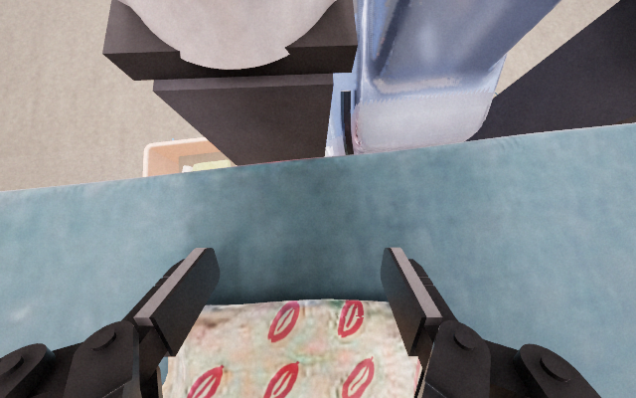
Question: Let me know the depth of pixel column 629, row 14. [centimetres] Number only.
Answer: 22.7

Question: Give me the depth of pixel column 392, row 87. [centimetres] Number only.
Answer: 31.5

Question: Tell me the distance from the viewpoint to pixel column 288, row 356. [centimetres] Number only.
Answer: 9.7

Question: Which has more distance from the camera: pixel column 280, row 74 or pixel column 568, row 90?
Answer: pixel column 568, row 90

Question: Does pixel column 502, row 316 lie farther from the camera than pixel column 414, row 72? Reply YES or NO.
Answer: NO

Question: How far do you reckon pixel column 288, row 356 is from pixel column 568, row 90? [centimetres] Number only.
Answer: 48.6

